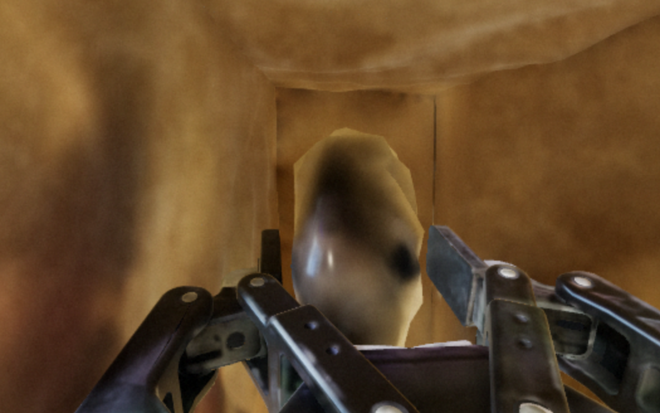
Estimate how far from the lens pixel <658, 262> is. approx. 193 mm
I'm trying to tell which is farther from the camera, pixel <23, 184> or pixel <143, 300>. pixel <143, 300>
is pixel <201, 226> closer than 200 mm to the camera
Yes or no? yes
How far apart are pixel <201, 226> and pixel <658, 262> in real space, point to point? approx. 198 mm
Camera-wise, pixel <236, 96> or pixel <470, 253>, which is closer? pixel <470, 253>
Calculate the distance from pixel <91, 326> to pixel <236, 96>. approx. 140 mm
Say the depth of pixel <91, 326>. approx. 90 mm
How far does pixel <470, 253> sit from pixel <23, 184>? approx. 127 mm
